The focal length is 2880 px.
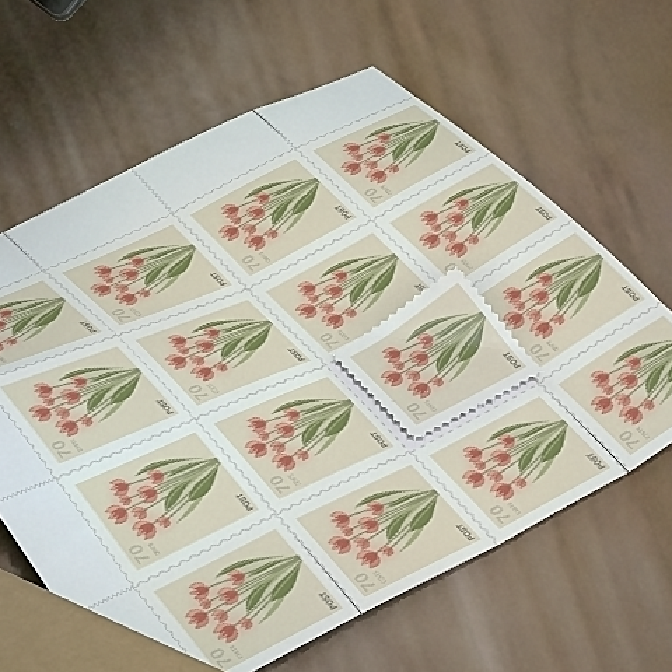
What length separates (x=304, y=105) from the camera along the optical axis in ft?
1.644

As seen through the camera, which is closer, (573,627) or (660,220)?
(573,627)

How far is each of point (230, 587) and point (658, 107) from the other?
0.439 ft

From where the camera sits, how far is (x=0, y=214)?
1.597 feet

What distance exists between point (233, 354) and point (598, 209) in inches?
2.84

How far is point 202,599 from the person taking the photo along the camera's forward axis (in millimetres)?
421

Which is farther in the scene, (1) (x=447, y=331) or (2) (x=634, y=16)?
(2) (x=634, y=16)

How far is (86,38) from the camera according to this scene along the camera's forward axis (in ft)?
1.705

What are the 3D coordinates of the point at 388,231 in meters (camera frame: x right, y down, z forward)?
(0.009, -0.017, 0.477)

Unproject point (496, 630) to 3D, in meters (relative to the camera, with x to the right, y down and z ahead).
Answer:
(0.024, 0.043, 0.423)

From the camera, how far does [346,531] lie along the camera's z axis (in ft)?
1.416

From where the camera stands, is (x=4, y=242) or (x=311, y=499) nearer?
(x=311, y=499)

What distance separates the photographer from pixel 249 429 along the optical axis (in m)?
0.444

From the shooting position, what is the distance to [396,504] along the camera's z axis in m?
0.436

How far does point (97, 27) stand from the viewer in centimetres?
52.2

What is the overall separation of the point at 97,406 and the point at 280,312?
0.125 ft

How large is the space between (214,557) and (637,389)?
7.4cm
